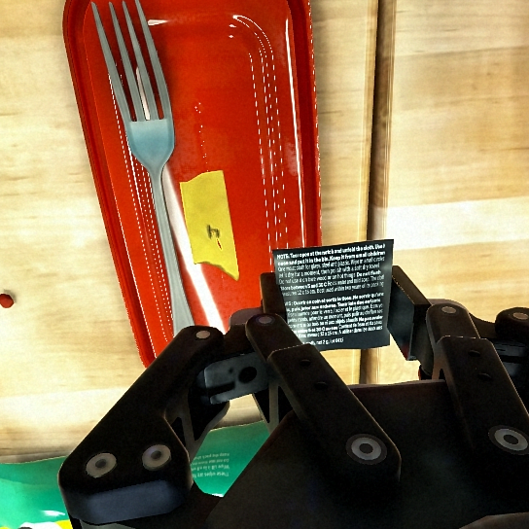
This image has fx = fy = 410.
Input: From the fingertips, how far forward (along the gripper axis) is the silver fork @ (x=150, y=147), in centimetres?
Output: About 6.4 centimetres
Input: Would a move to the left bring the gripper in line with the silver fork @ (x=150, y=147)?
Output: Yes
